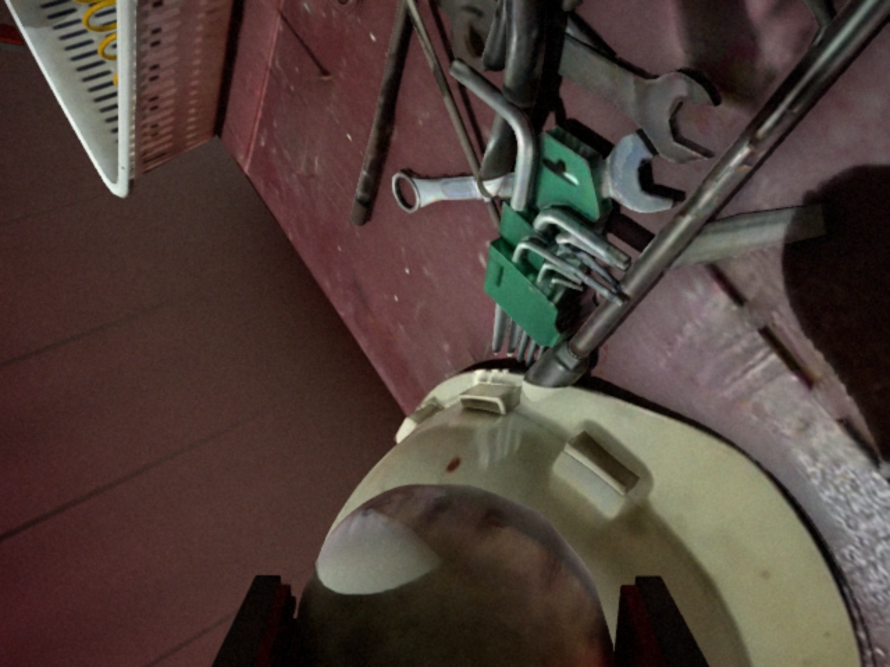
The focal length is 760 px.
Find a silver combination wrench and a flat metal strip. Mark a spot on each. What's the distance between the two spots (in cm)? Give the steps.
Silver combination wrench: pixel (622, 163), depth ≈ 27.3 cm
Flat metal strip: pixel (743, 239), depth ≈ 25.1 cm
Difference in the image plane ≈ 4.6 cm
Depth difference = 27.3 − 25.1 = 2.2 cm
Distance = √(difference in the image plane² + depth difference²) = √(4.6² + 2.2²) = 5.1 cm
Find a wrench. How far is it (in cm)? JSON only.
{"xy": [636, 100], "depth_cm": 26.2}
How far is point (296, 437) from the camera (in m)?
0.920
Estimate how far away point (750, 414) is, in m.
0.282
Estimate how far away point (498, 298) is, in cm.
34.0
